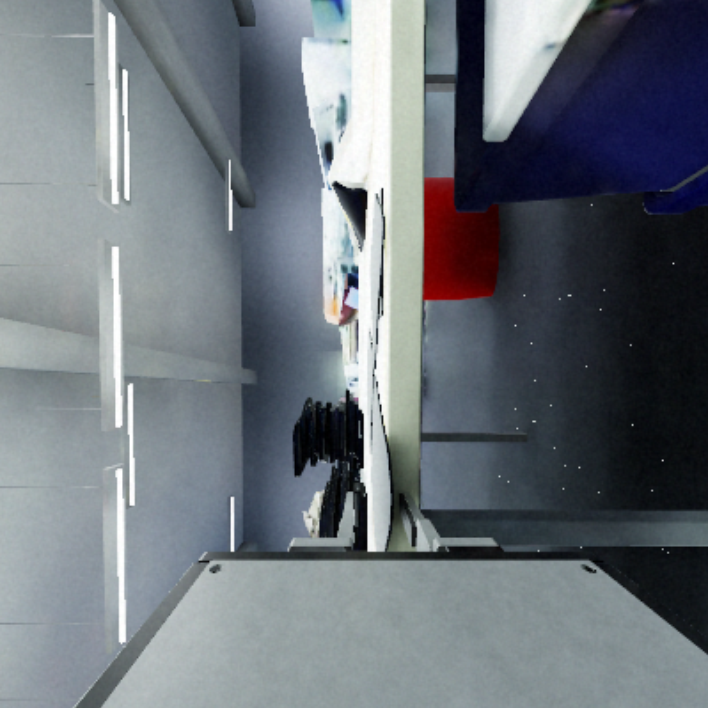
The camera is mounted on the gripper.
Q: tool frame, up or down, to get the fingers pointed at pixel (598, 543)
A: down
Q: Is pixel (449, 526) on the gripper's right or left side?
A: right
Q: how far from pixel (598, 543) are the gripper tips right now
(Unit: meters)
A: 0.423 m
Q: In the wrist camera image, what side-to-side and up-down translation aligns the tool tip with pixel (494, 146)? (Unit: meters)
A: 0.120 m to the right, then 0.310 m up
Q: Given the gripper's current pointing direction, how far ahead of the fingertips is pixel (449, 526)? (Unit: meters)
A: 0.203 m
